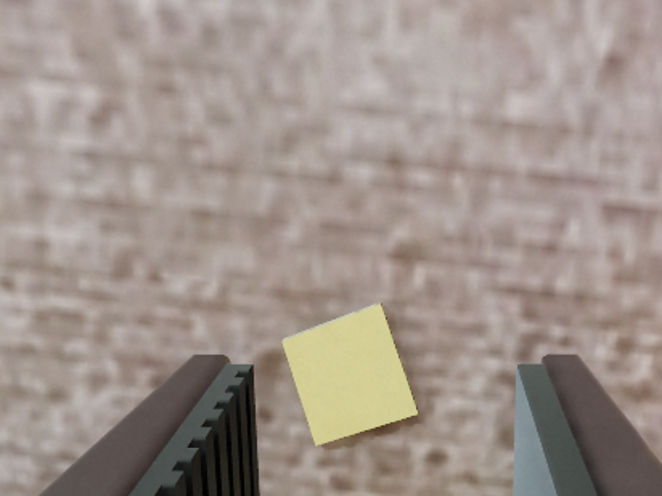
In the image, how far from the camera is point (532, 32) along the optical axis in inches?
4.28

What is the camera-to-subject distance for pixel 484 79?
11.1cm

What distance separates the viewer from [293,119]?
0.116m

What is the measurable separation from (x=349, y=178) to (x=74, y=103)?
0.041 m

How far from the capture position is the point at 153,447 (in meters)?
0.069

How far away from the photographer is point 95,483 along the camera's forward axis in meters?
0.062

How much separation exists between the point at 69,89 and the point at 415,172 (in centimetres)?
5.2

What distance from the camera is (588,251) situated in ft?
0.374

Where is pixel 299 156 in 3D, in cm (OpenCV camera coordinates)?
(-0.4, -1.4, 11.7)

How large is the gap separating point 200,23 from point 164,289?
0.040 meters

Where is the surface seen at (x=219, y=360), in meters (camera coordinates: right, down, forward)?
(-0.012, 0.013, 0.090)

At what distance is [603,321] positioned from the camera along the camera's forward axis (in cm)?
11.6

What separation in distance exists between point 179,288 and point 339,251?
2.5 centimetres

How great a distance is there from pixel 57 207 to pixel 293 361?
0.042 metres

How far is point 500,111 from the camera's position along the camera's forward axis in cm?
11.2

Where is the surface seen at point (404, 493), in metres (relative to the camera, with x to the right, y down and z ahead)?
(0.012, 0.040, 0.126)

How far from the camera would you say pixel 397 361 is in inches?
4.67

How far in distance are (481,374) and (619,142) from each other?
41 millimetres
